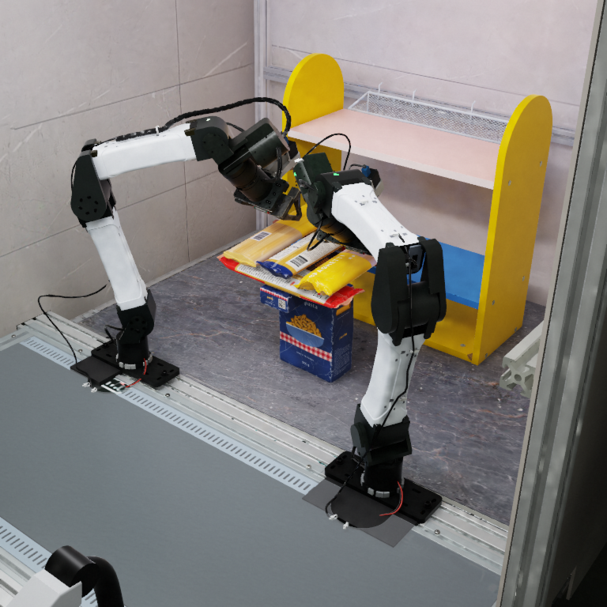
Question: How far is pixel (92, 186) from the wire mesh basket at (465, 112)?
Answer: 2.9 ft

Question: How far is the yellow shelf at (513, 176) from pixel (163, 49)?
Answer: 2.9 ft

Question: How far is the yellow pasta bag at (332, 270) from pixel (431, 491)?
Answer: 1.4 ft

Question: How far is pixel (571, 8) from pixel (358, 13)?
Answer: 1.7 ft

